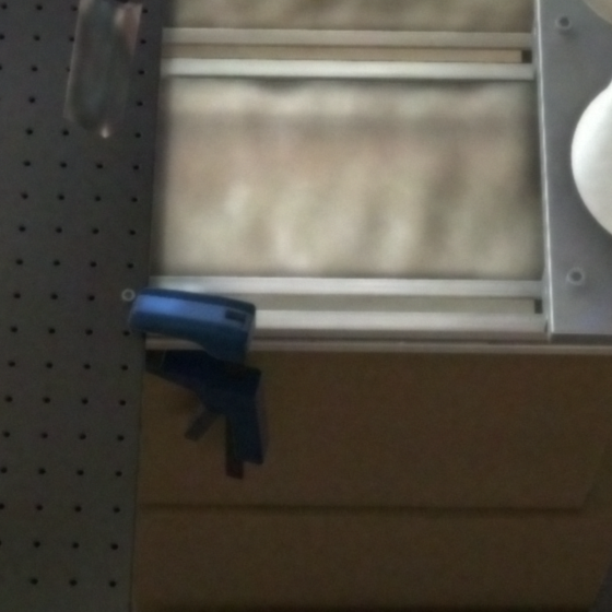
Please verify whether the lens is less than 2 ft from the blue bar clamp at (x=214, y=380). No.
Answer this for the image: point (x=609, y=293) closer to the camera than point (x=269, y=478)? Yes.
For this photo, is point (x=593, y=222) or point (x=353, y=521) closer to the camera? Point (x=593, y=222).
Tell me the distance from the viewpoint to point (x=411, y=360). A rough figure will do. 6 ft.
Camera distance of point (x=19, y=25)? A rough figure will do. 6 ft.
